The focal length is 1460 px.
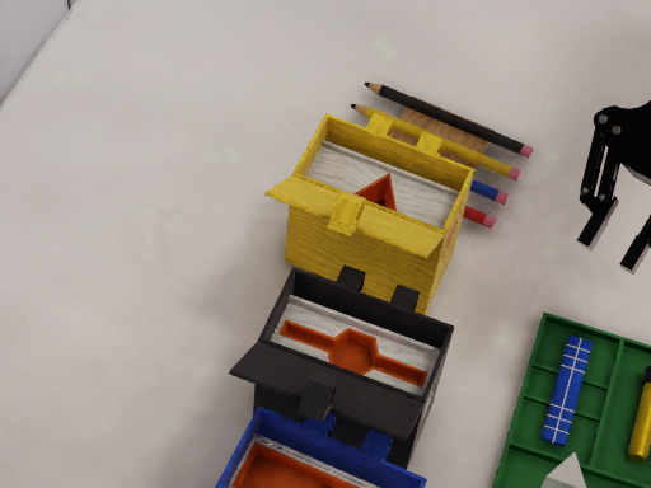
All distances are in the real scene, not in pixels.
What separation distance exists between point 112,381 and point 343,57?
314 millimetres

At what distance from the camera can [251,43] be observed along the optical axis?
108.4cm

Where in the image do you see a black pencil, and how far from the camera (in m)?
[413,104], 1.043 m

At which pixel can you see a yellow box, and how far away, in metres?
[349, 178], 0.925 metres

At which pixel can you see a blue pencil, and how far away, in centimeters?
(479, 189), 100.5 centimeters

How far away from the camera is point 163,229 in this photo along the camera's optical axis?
98.8 centimetres

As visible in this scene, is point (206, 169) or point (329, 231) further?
point (206, 169)

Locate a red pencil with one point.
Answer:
(474, 215)

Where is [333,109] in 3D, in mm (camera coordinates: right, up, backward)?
(6, 97, -1055)

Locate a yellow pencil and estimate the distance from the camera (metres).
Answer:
(399, 126), 1.031 metres

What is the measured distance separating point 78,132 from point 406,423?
37.1cm

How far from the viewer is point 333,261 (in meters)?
0.95

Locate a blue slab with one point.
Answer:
(563, 395)

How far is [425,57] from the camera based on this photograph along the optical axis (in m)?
1.09

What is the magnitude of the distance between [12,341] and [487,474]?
31.2cm

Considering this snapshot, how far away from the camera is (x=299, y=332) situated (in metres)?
0.87

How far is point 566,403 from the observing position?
924 mm

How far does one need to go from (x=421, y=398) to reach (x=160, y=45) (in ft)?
1.28

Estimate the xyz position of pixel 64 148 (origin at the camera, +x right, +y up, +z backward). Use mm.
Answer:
(-182, 67, -1019)

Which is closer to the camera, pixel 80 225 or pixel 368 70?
pixel 80 225

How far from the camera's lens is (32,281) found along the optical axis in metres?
0.96

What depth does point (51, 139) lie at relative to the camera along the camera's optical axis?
102.3 centimetres

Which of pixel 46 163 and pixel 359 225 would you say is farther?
pixel 46 163
